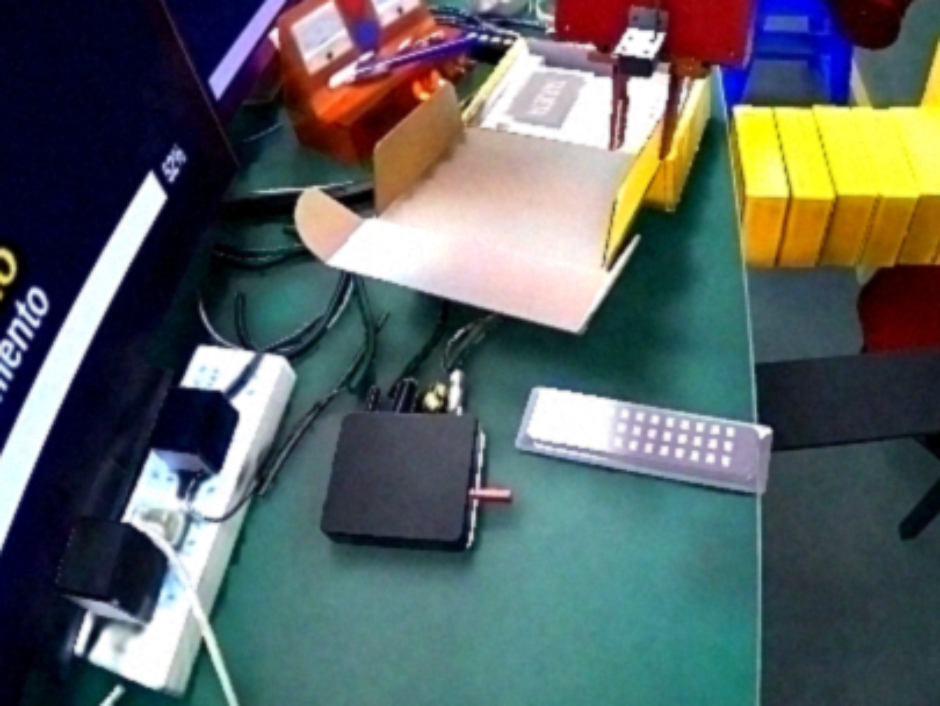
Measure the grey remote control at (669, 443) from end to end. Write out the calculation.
Real size ~ 18.5 cm
Edges: (522, 418), (767, 460)
Apparent size = sqrt((767 - 522)**2 + (460 - 418)**2) = 249 px
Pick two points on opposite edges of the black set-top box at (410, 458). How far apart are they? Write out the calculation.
Real size ~ 11.0 cm
Edges: (336, 450), (480, 467)
Apparent size = sqrt((480 - 336)**2 + (467 - 450)**2) = 145 px
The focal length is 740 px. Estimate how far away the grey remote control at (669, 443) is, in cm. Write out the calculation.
Depth = focal length * real size / apparent size = 740 * 18.5 / 249 = 55.0 cm
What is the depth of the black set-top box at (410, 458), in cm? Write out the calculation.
Depth = focal length * real size / apparent size = 740 * 11.0 / 145 = 56.1 cm
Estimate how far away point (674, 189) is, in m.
0.659
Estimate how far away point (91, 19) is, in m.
0.467
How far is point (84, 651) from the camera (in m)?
0.439
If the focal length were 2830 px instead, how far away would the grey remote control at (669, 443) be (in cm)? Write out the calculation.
Depth = focal length * real size / apparent size = 2830 * 18.5 / 249 = 210.3 cm
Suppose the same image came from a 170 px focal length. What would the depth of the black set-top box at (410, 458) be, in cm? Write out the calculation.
Depth = focal length * real size / apparent size = 170 * 11.0 / 145 = 12.9 cm
